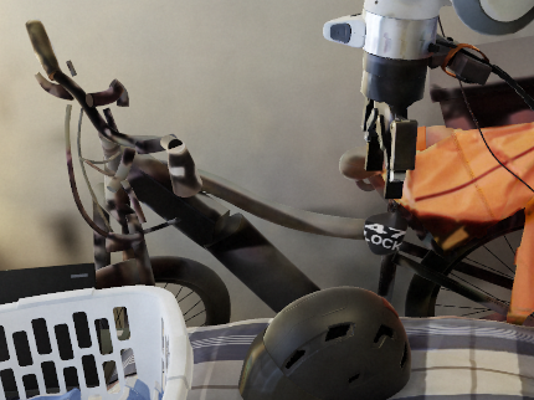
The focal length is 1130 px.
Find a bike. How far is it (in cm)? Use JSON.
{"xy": [184, 194], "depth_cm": 219.7}
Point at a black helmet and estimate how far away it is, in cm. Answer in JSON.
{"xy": [303, 347], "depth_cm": 181.4}
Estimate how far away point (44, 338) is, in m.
2.040
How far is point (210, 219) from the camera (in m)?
2.534
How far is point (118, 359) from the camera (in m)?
1.839
